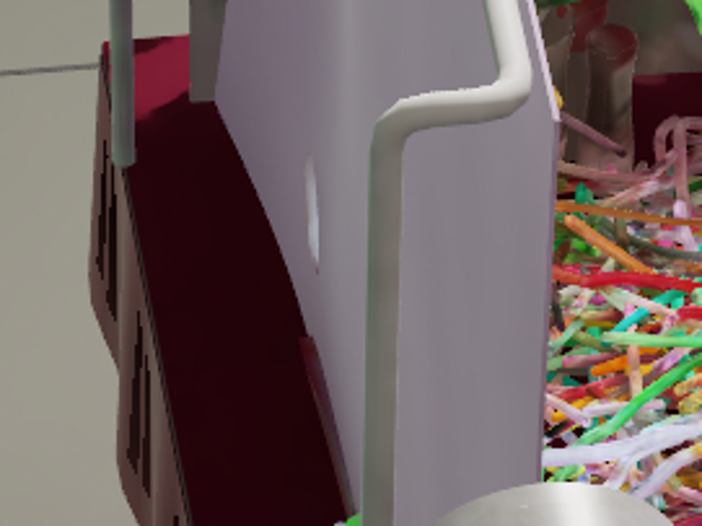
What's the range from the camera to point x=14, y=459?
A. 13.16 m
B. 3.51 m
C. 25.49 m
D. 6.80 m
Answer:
B
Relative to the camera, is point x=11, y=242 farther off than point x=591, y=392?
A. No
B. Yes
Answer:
B
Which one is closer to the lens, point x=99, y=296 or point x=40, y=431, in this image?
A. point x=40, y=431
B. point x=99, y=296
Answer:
B
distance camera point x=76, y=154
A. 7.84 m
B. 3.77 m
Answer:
B
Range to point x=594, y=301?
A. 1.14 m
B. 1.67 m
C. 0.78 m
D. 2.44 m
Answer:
D
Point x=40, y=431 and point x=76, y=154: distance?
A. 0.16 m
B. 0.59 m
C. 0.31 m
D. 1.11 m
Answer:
C
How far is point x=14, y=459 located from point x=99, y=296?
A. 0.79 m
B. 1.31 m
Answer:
A
